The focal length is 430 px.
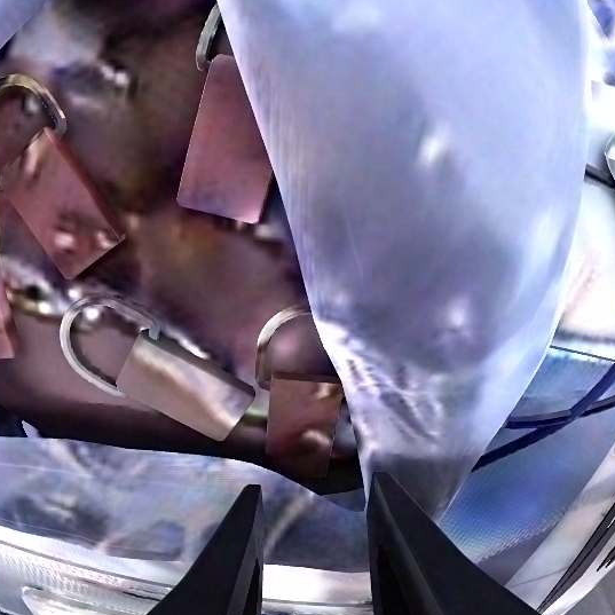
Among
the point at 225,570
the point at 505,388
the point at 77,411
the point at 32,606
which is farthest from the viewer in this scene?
the point at 32,606

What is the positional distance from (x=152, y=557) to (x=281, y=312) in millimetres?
67

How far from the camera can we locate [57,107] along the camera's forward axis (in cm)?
6.7

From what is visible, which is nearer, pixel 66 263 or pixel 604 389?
pixel 66 263

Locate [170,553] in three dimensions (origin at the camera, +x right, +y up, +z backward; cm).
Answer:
(-3.4, -5.9, -8.7)

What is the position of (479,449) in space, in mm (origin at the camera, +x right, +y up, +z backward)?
(39, -31, -86)

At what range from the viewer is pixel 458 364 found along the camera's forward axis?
0.067 m

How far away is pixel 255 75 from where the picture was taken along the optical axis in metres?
0.052

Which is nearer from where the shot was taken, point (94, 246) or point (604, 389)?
point (94, 246)

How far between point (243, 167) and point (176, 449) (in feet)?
0.235

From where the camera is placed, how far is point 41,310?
8.6 cm

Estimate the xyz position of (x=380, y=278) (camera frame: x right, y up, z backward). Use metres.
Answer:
(0.011, 0.004, -0.061)

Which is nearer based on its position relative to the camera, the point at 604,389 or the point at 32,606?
the point at 604,389

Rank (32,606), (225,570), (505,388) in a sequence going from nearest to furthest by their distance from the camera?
(225,570)
(505,388)
(32,606)

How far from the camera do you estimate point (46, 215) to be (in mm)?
73

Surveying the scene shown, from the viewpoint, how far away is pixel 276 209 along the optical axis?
8.1cm

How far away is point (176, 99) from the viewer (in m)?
0.072

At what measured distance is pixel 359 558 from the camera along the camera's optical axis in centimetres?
9.6

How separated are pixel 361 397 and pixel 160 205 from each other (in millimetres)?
56

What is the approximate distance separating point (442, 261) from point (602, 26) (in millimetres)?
71

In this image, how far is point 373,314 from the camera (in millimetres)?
66

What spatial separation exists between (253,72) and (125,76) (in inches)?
1.35

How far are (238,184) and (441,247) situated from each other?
0.038m
